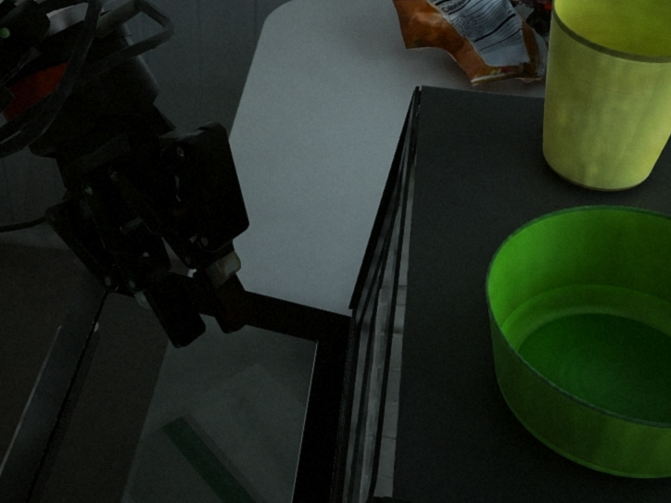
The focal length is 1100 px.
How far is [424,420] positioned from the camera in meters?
0.431

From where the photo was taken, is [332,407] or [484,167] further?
[332,407]

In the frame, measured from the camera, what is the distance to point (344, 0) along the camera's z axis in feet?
3.597

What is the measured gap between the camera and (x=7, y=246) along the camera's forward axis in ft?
6.247

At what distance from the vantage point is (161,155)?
53.9 centimetres

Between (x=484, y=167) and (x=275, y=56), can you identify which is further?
(x=275, y=56)

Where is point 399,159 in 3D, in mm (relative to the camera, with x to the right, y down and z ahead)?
(38, -54, 651)

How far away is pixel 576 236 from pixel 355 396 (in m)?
0.231

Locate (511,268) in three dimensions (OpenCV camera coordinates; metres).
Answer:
(0.072, 0.007, 0.454)

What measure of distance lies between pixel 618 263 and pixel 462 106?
6.15 inches

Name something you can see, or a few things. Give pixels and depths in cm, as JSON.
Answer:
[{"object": "snack bag", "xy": [453, 18], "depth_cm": 99.7}]

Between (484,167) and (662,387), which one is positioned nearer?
(662,387)

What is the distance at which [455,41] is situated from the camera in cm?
99.9

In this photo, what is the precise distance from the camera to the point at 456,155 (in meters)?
0.564

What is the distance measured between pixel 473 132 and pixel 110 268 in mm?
211

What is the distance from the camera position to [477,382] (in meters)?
0.447

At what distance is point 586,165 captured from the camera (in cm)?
53.4

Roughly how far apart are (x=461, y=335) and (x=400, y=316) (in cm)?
23.0
